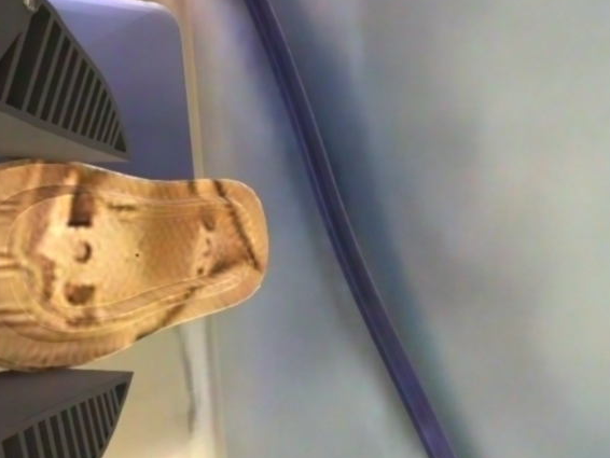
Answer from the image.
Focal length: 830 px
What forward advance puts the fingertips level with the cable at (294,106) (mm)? The cable is 70 millimetres ahead.
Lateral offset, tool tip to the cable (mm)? It's 29 millimetres to the right.
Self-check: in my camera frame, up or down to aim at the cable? Direction: up.
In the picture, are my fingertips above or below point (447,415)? The fingertips appear above point (447,415) in the picture.
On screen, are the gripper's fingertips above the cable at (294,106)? No.
